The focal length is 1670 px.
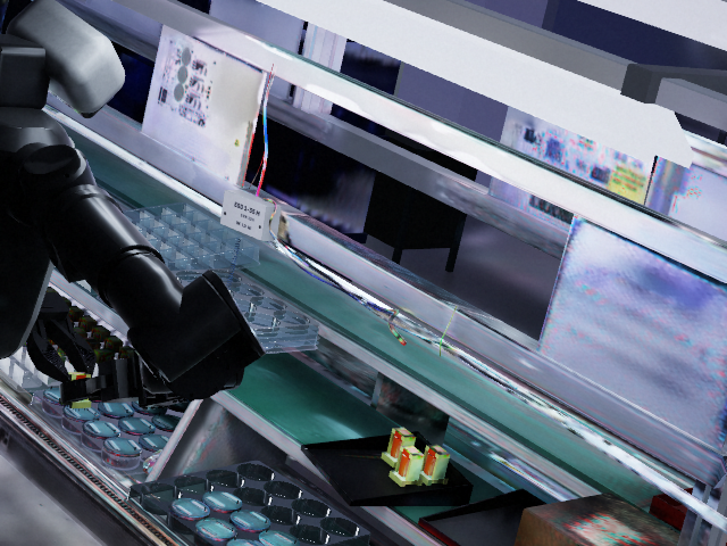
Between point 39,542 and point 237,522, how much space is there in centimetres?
33.5

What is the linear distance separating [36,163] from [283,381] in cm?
70.7

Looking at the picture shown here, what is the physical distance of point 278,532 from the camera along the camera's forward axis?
2.447 metres

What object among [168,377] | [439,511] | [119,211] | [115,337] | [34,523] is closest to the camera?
[168,377]

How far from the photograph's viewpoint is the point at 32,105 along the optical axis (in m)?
2.222

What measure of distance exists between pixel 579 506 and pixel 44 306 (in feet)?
2.785

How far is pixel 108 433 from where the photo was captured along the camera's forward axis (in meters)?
2.651

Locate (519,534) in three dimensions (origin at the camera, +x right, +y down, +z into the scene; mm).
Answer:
(196, 327, 2096)

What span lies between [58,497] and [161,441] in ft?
0.642

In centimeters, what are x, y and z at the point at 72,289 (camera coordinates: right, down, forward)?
(-49.6, 2.8, 284.5)

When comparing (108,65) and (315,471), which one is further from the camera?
(315,471)

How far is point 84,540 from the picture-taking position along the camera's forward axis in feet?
8.524

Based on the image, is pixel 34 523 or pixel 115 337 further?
pixel 115 337

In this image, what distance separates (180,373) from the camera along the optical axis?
6.113 ft

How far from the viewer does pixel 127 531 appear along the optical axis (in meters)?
2.551

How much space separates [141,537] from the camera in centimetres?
249.4

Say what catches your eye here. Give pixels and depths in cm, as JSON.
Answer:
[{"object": "conveyor rails", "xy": [7, 393], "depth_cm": 279.8}, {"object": "teal round disc", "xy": [253, 526], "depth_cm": 245.4}, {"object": "yellow transformer", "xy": [404, 469], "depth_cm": 232.0}, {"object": "clear tray", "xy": [131, 463], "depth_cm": 259.6}, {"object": "light grey box", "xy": [253, 212], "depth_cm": 239.1}, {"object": "black tray", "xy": [361, 456], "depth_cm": 239.6}]

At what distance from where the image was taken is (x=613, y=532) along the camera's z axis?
2075 mm
